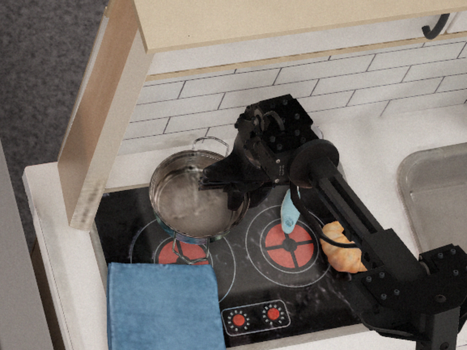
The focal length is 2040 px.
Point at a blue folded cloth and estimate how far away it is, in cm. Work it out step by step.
Location: (150, 326)
Edges: (107, 316), (220, 316)
Apparent size = 220 - 107 = 113 px
Actual size ≈ 11.3 cm
Distance from the camera = focal length · actual size / apparent size = 2040 · 11.3 / 113 = 204.0 cm
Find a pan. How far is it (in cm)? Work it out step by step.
Location: (189, 219)
Edges: (177, 152), (221, 238)
Apparent size = √((221 - 177)² + (238 - 152)²) = 97 px
Actual size ≈ 10.0 cm
Distance from the camera = focal length · actual size / apparent size = 2040 · 10.0 / 97 = 210.3 cm
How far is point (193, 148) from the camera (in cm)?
202.2
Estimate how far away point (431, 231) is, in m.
2.187
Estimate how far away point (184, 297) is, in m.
2.012
